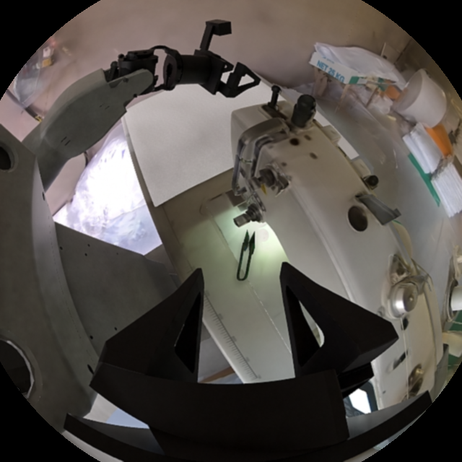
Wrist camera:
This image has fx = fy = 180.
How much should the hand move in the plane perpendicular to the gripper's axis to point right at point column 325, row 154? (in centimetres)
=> right: 8.0 and up: 6.9
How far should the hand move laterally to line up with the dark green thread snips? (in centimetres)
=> right: 3.6
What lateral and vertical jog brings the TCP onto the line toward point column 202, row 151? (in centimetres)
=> left: 7.0 and up: 3.5
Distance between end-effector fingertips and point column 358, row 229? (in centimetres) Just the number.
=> 9.8
